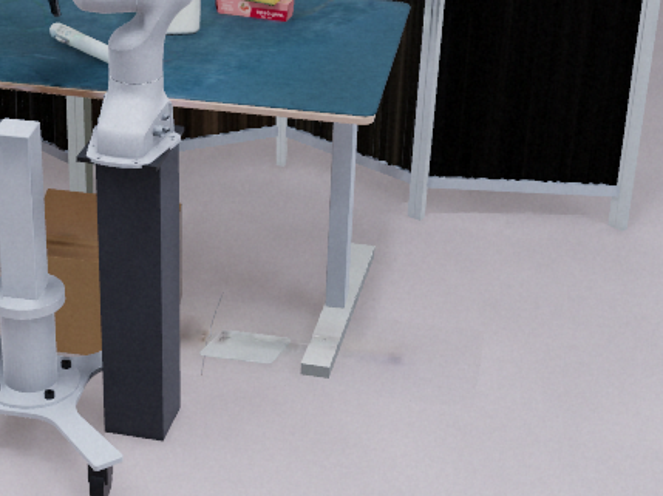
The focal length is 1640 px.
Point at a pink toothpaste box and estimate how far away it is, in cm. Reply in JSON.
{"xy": [232, 6], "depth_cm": 406.6}
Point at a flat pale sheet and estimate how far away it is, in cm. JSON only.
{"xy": [269, 349], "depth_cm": 406.9}
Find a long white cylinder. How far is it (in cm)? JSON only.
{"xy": [65, 31], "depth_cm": 386.7}
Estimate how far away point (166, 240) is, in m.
3.514
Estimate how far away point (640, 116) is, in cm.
448.0
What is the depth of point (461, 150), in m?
4.601
